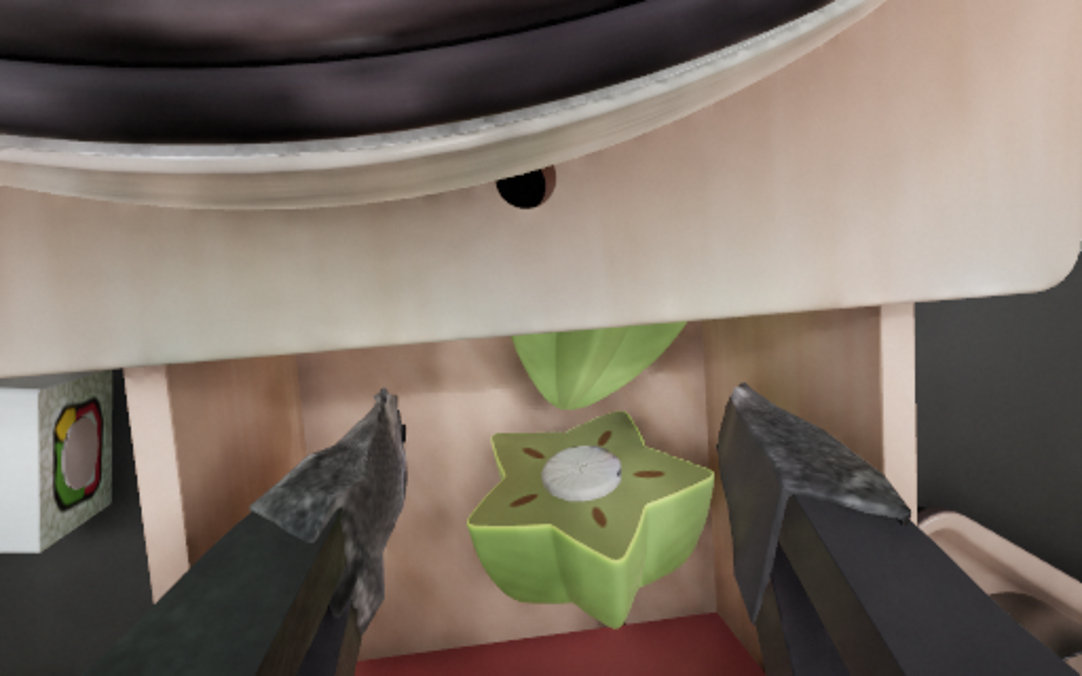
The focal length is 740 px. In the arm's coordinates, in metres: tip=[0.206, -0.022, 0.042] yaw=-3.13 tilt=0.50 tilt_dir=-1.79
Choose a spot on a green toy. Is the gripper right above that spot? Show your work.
Green toy: pixel (616, 527)
Spot straight below the gripper: (521, 367)
Offset right in the picture ≈ 0.015 m
Offset up in the picture ≈ -0.027 m
Picture right, in the arm's axes = (cos(yaw), sin(yaw)) = (cos(-3.13), sin(-3.13)) = (-1.000, -0.012)
Picture up, in the arm's axes = (-sin(yaw), cos(yaw)) = (0.012, -1.000)
Move = offset right · picture right + offset up · picture up = 0.015 · (-1.000, -0.012) + (-0.027) · (0.012, -1.000) = (-0.015, 0.027) m
Goal = tip + move = (0.206, -0.022) + (-0.015, 0.027) = (0.191, 0.005) m
Length of the move = √((-0.015)² + 0.027²) = 0.031 m
Lined up (within 0.02 m)? 0.031 ≥ 0.02, so no
